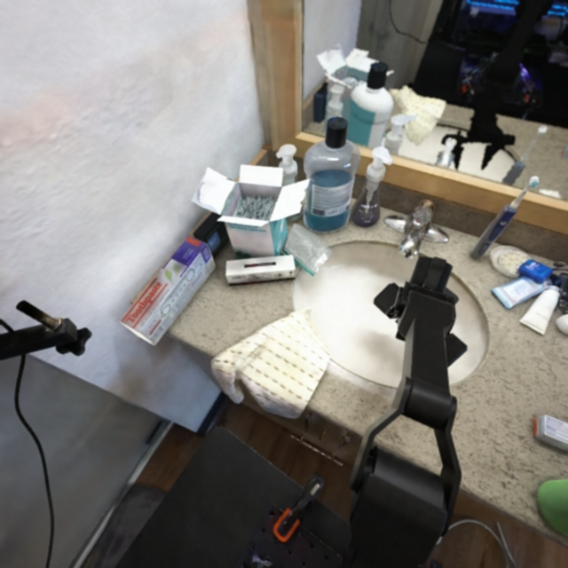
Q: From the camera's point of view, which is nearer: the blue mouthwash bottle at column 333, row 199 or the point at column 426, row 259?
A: point at column 426, row 259
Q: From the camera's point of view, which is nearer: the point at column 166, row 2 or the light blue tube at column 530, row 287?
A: point at column 166, row 2
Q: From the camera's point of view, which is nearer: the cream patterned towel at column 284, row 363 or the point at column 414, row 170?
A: cream patterned towel at column 284, row 363
